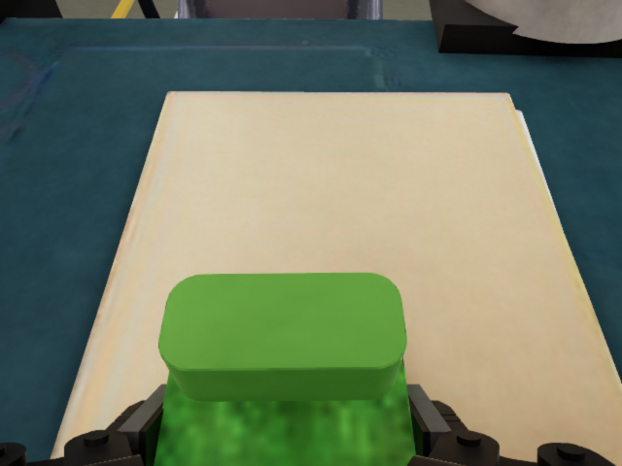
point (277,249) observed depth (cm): 23.3
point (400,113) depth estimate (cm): 29.5
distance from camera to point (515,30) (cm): 33.1
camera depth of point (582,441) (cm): 17.9
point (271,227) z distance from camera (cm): 24.2
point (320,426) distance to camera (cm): 12.0
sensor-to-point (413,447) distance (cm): 11.7
